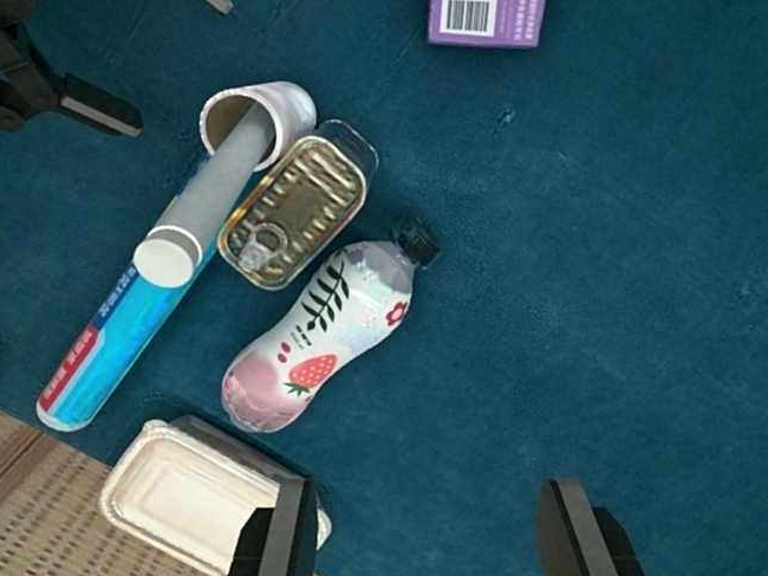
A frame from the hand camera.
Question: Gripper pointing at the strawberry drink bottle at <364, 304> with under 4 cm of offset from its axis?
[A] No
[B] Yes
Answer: A

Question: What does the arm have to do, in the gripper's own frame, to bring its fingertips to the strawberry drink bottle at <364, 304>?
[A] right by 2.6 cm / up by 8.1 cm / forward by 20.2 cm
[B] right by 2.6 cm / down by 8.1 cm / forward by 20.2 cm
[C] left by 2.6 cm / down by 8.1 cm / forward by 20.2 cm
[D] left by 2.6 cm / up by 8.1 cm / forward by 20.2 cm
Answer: C

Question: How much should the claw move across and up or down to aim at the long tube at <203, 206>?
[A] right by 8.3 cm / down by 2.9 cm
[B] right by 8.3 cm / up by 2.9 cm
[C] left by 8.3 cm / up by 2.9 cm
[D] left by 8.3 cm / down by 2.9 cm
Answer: C

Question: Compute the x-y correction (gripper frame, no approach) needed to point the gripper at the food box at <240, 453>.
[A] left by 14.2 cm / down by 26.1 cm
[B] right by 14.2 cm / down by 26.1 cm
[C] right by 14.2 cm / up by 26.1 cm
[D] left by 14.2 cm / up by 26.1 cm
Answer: A

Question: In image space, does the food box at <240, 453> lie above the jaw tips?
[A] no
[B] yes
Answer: B

